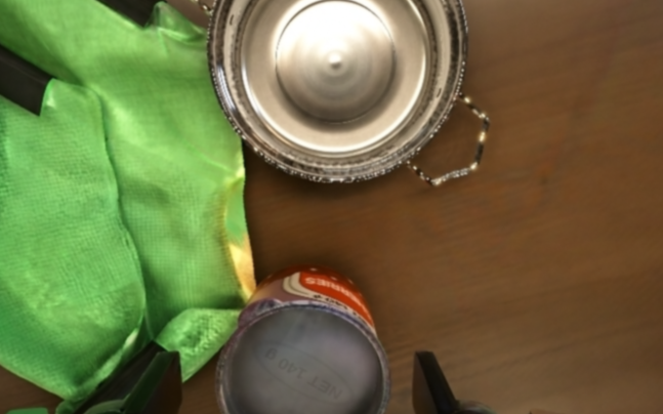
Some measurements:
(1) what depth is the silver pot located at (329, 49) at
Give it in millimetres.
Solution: about 210 mm
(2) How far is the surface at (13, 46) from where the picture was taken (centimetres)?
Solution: about 20.6 cm
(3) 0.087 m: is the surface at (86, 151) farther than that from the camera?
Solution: yes
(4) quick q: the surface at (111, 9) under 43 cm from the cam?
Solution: yes
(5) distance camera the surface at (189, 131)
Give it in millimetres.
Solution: about 214 mm
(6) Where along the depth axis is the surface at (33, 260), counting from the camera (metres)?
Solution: about 0.217 m
